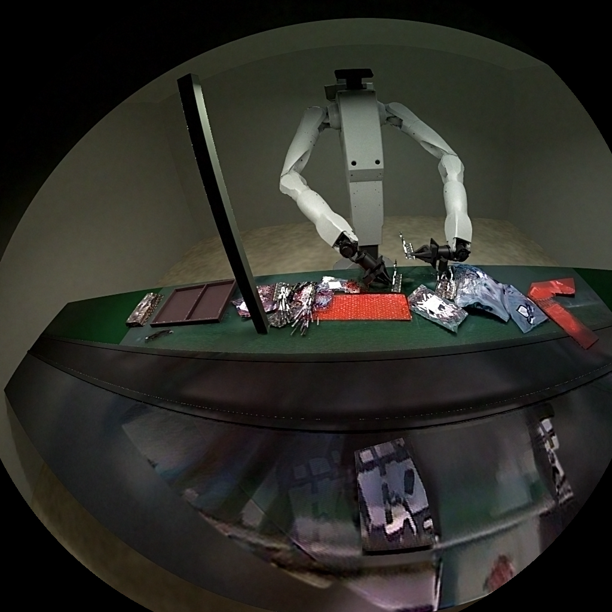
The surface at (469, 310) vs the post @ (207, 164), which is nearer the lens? post @ (207, 164)
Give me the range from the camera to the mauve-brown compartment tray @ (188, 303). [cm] 106.1
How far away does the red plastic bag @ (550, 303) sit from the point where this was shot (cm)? 62.7
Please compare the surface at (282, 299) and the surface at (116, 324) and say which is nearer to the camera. surface at (282, 299)
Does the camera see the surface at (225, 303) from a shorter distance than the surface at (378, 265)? no
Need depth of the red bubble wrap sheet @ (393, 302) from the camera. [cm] 82.9
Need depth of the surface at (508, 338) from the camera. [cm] 59.3
